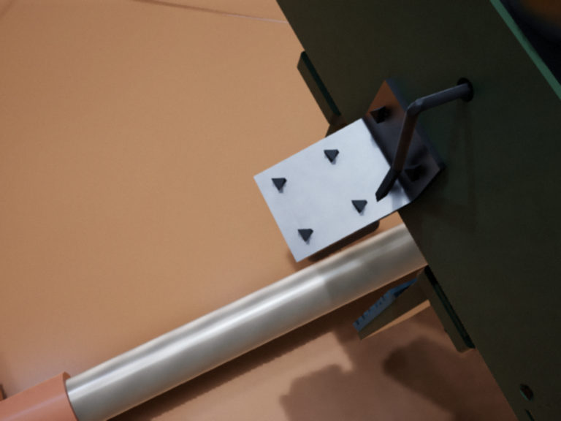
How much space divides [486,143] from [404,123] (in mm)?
18

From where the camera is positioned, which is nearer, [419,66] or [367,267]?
[419,66]

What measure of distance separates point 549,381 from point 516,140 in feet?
0.185

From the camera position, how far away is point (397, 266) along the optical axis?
0.277 m

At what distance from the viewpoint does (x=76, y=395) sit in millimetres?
251

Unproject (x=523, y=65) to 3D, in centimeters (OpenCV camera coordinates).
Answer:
(4.5, -2.7, 12.1)

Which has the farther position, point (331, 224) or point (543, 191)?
point (331, 224)

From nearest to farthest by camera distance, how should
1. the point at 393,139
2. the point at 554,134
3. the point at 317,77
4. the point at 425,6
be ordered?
1. the point at 554,134
2. the point at 425,6
3. the point at 393,139
4. the point at 317,77

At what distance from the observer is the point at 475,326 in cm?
16.6

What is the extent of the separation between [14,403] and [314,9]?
0.603 ft

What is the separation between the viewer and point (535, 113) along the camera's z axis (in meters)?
0.123

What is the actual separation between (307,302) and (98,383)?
0.291ft

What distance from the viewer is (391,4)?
0.497ft

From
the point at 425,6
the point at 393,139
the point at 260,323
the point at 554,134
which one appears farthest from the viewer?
the point at 260,323

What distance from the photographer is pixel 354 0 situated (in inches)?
6.50

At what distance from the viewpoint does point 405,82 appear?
0.157 m

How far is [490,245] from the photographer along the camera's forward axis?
149 millimetres

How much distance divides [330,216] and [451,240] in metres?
0.031

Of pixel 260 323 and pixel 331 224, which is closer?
pixel 331 224

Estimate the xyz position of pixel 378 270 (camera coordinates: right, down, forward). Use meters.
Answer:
(0.042, 0.026, 0.275)

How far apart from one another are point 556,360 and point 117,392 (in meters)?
0.171

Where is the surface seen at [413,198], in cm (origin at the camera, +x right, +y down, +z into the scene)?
(3.4, -0.3, 16.7)

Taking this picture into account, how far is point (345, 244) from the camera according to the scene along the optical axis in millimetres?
184
